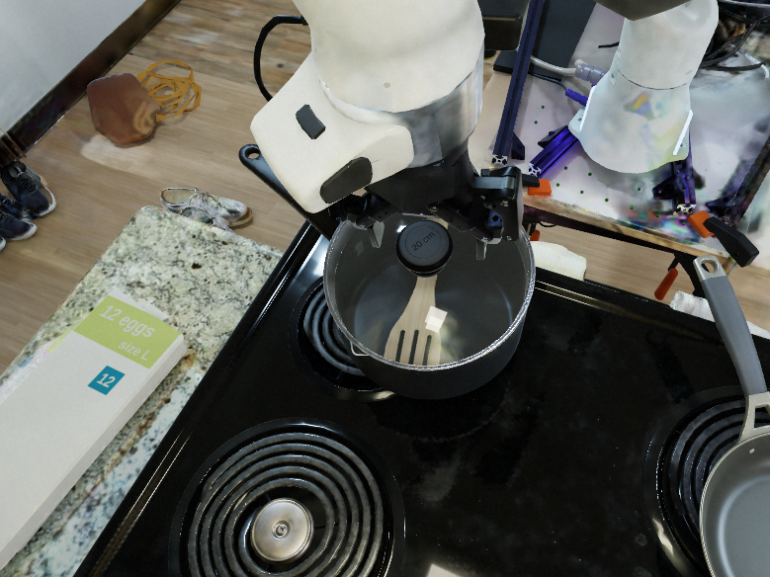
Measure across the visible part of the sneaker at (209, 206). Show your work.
Physical size ≈ 31.8 cm
Endpoints: (160, 194), (251, 217)
Size in the image = √((251 − 160)² + (217 − 194)²) = 94 px
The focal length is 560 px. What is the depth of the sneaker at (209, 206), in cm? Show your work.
Distance = focal length × physical size / size in the image = 560 × 31.8 / 94 = 189.4 cm
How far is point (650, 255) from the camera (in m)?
1.755
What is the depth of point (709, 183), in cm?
88.3
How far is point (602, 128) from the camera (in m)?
0.840
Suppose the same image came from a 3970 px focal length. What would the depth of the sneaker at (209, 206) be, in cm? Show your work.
Distance = focal length × physical size / size in the image = 3970 × 31.8 / 94 = 1343.0 cm
